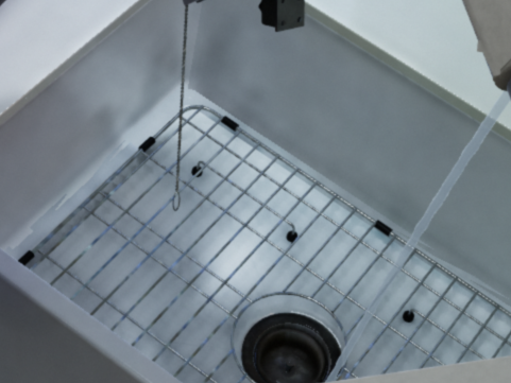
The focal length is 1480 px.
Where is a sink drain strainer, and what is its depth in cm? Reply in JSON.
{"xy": [303, 360], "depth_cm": 159.7}
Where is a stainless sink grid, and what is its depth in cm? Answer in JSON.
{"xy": [149, 142], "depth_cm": 167.9}
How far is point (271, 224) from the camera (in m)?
1.668
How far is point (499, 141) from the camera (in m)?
1.513
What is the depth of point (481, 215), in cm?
159.3
